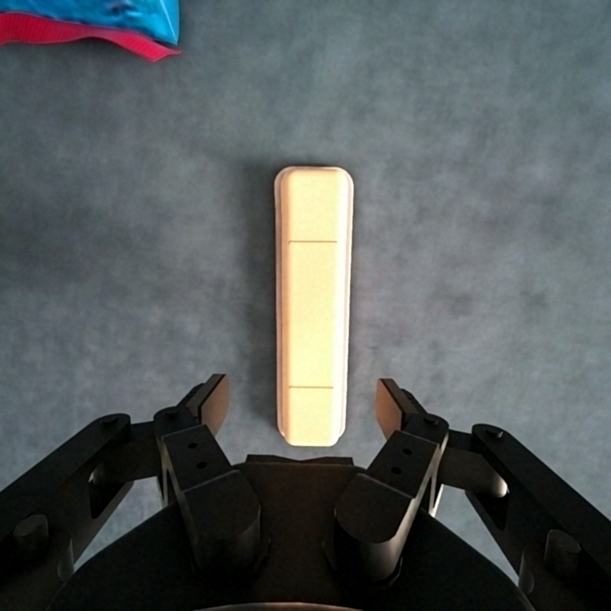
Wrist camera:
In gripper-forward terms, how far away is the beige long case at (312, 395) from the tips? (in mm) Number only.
45
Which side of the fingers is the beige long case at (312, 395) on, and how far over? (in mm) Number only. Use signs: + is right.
7
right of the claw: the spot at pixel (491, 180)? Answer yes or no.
yes
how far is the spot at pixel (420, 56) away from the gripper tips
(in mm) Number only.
224
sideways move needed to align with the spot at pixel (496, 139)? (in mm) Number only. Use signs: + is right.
130
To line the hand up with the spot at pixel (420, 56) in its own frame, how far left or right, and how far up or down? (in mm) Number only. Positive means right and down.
(77, -201)
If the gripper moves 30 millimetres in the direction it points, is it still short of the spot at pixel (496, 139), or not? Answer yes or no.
yes
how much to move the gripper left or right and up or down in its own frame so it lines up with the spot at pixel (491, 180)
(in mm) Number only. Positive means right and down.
(129, -124)
